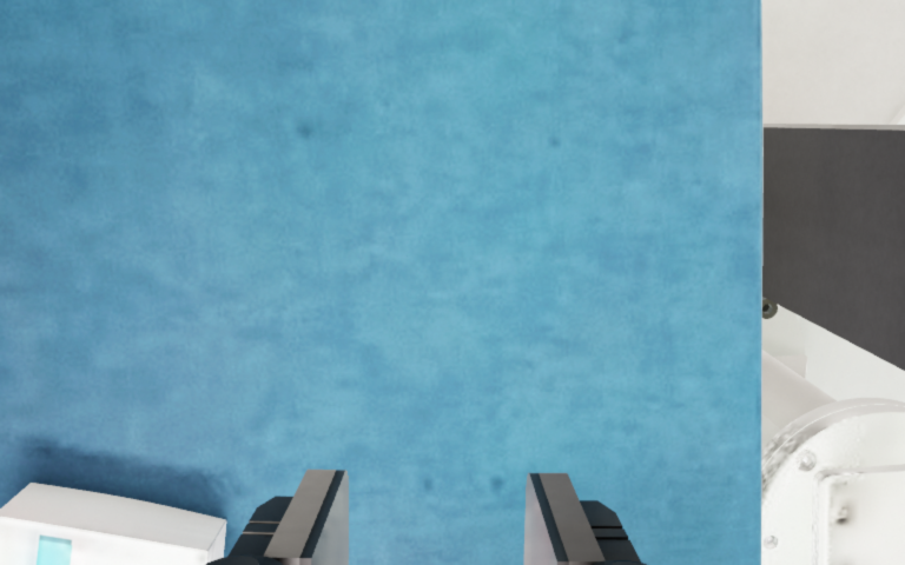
Where does the spot at pixel (113, 281) sit relative to the end effector, in its frame, along all three axes (millimetres)?
Answer: 151 to the left, 8 up and 255 forward
In tool terms, how much left/right and up/down until the tool tip points at the spot at pixel (622, 257) (millimetres)?
Answer: 83 to the right and 18 up
Robot, is the spot at pixel (110, 300) under 200mm from your finger tips? True or false?
Answer: False.
would 100mm of forward travel leave the gripper short of the spot at pixel (622, 257)
True or false?
Answer: True.
